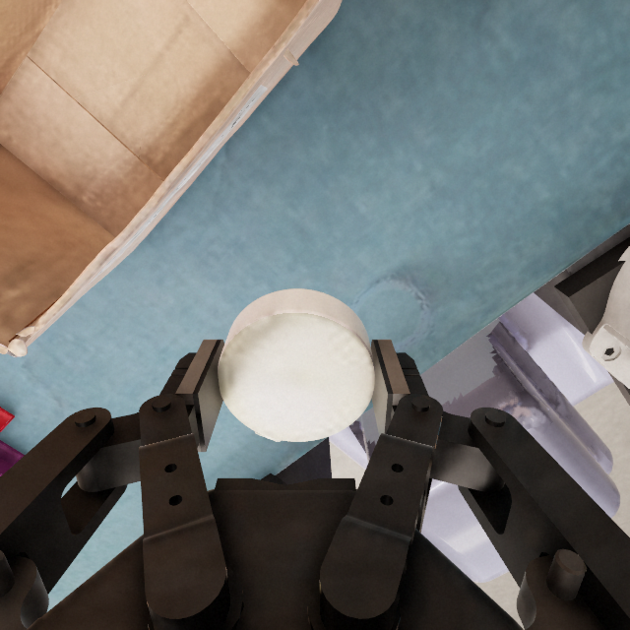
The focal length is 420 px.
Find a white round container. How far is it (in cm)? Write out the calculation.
Location: (307, 352)
Edges: (218, 365), (373, 365)
Size in pixels = 373 - 218 = 155 px
Real size ≈ 5.3 cm
Depth = focal length × real size / size in pixels = 420 × 5.3 / 155 = 14.4 cm
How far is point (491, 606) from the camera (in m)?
0.070
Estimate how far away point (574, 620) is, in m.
0.073
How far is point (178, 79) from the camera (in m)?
0.283
